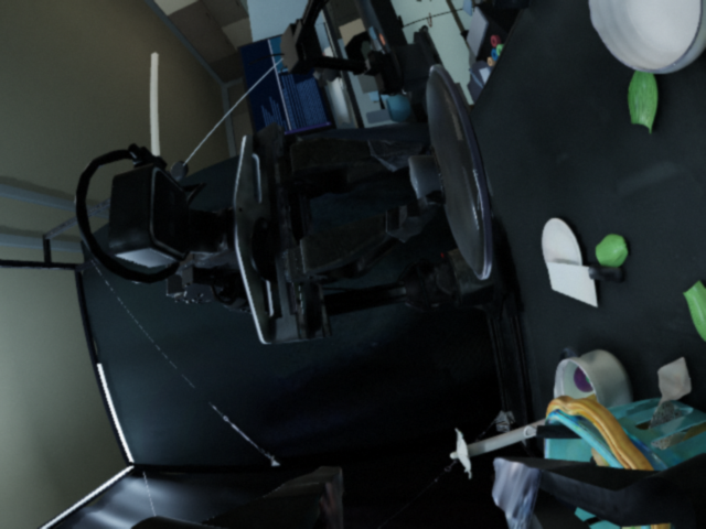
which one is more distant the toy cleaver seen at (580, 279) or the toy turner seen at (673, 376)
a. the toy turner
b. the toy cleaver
b.
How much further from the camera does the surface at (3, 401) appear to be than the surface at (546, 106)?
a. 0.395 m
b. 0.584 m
b.
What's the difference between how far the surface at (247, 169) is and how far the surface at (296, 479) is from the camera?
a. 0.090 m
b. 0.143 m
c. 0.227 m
b.
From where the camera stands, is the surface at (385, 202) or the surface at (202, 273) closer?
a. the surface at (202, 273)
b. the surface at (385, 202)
a.
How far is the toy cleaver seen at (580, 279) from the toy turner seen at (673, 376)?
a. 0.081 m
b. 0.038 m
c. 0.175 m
c.
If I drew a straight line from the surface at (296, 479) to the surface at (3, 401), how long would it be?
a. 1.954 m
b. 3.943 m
a.
